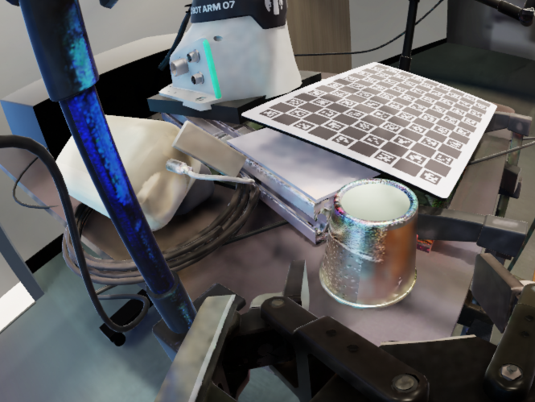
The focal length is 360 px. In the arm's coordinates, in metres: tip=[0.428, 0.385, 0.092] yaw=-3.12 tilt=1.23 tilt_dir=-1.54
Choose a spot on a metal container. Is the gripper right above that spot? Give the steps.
Metal container: pixel (364, 263)
Where the gripper would land: (380, 346)
Error right in the picture: about -0.009 m
Error up in the picture: about 0.036 m
Picture right, in the arm's axes = (cos(yaw), sin(yaw)) = (cos(-3.12), sin(-3.12)) = (-1.000, -0.022)
Picture up, in the arm's axes = (-sin(yaw), cos(yaw)) = (0.022, -1.000)
Move = error right * picture right + error up * picture up = -0.009 * (-1.000, -0.022) + 0.036 * (0.022, -1.000) = (0.010, -0.036) m
Target = tip + move = (0.428, 0.385) + (0.010, -0.036) = (0.438, 0.349) m
Distance to move = sqrt(0.010^2 + (-0.036)^2) = 0.037 m
Lined up (within 0.02 m)? 0.037 >= 0.02, so no
